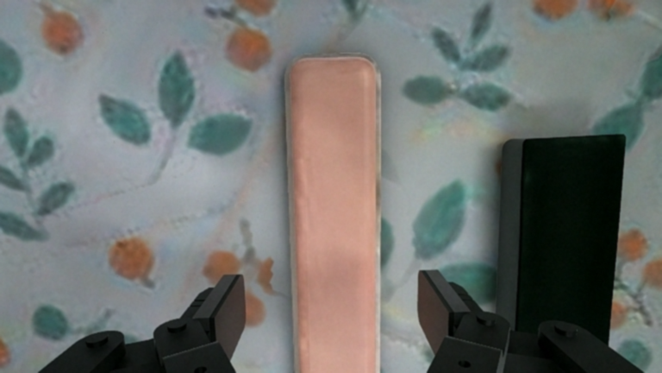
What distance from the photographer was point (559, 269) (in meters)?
0.193

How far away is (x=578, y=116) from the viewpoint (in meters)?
0.209

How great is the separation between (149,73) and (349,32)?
0.109 m

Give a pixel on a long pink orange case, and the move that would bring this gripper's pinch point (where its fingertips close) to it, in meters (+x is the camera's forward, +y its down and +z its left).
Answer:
[348,329], offset (0.054, 0.034, -0.009)

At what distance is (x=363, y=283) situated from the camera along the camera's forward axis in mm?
200

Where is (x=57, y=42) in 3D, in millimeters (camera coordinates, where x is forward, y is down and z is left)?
(203, -76, 145)

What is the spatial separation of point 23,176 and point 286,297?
162mm

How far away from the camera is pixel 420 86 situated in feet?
0.676

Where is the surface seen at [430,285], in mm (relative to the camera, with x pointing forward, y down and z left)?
(131, 34, -34)

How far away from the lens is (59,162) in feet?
0.697

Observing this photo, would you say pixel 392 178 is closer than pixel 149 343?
No

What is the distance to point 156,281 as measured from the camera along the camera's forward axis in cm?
22.3

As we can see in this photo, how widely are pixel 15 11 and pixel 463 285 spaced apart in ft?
0.939

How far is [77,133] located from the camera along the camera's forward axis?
210 mm

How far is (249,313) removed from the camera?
0.226 metres

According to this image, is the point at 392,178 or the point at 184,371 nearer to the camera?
the point at 184,371

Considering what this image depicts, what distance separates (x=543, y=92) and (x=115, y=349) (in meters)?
0.222

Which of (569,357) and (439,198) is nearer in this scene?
(569,357)
